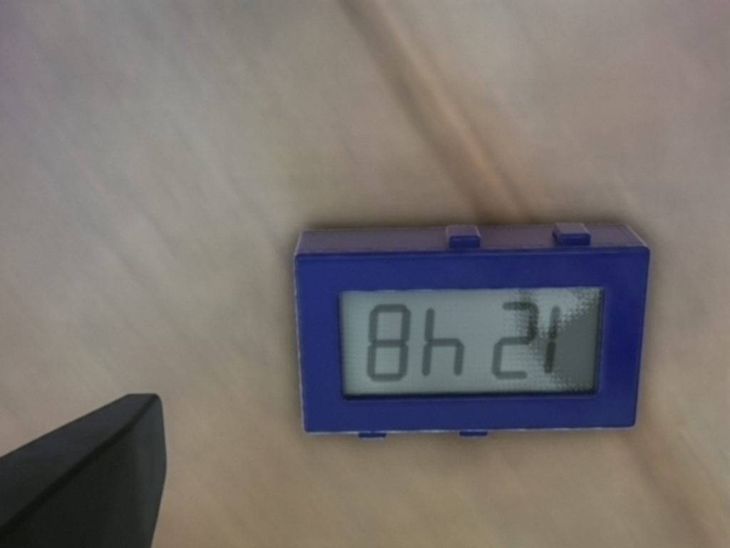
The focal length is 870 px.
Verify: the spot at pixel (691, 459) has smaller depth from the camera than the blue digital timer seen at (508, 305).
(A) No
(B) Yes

(A)

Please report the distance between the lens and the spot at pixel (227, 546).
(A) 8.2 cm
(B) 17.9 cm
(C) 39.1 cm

(B)

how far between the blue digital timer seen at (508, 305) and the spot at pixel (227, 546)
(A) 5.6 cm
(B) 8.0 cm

(B)

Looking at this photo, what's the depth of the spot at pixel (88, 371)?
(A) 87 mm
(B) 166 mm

(B)

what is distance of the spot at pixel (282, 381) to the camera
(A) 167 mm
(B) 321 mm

(A)

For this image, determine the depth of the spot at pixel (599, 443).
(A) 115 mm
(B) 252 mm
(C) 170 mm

(C)

